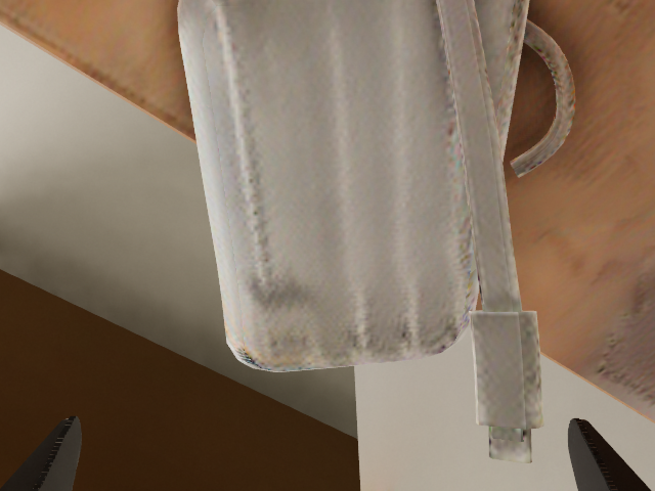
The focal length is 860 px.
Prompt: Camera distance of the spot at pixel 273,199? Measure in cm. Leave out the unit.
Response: 17.3

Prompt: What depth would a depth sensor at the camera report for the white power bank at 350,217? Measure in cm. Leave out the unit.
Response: 17.6

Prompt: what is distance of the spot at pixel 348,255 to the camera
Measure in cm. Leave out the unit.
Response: 18.2

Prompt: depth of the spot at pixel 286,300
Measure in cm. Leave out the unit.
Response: 18.9

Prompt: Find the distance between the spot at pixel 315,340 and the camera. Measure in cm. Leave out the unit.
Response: 19.6

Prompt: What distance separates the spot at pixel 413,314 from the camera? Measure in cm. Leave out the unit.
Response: 19.3

